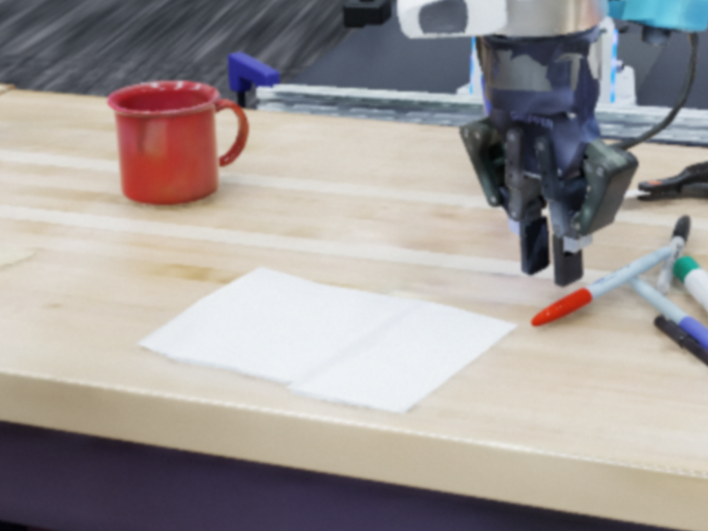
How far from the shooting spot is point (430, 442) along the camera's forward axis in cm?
102.0

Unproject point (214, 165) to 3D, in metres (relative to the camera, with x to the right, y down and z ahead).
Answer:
(-0.113, -0.081, 1.420)

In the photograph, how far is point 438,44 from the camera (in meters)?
2.048

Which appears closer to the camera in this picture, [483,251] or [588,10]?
[588,10]

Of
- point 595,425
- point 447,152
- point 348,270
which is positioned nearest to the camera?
point 595,425

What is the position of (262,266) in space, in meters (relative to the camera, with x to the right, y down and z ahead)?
(-0.067, 0.001, 1.279)

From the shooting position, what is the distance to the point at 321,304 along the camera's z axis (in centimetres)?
119.9

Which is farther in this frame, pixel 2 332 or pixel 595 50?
pixel 2 332

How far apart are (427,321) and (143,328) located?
19.0 centimetres

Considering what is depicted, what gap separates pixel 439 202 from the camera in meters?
1.400

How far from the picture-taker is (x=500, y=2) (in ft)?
3.425

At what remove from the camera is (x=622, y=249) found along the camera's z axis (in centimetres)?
128.9

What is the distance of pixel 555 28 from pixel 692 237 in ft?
1.045

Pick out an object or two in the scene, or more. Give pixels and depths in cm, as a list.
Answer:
- white paper [375, 350]: 112.5 cm
- red mug [167, 169]: 139.2 cm

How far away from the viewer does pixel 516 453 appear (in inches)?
39.42

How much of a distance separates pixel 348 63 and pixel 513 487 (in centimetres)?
103.9

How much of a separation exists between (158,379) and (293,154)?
0.467 m

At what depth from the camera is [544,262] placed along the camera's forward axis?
1.171m
